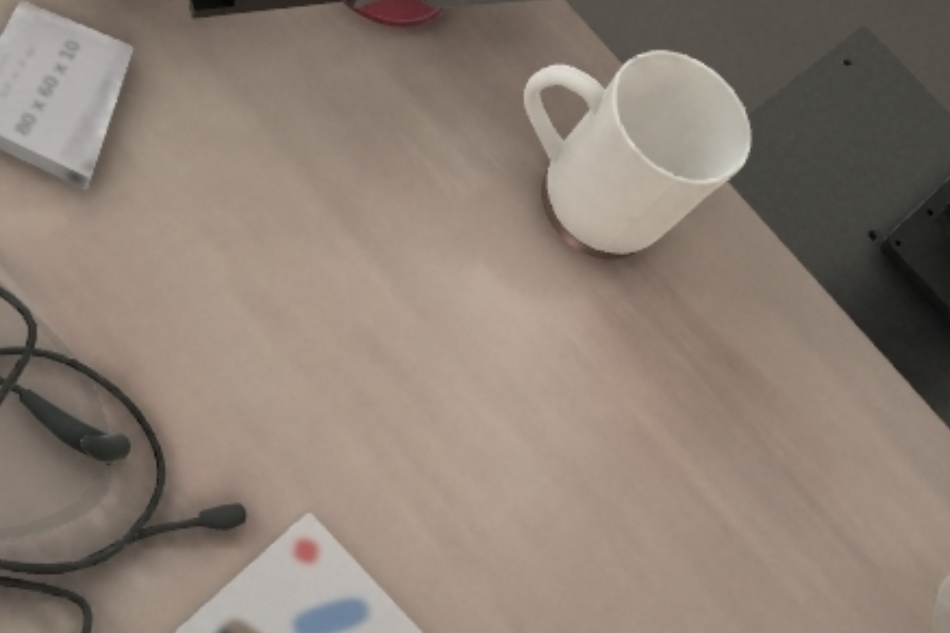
Determine whether the white mug is narrower than 30 centimetres.
Options: Yes | No
-> Yes
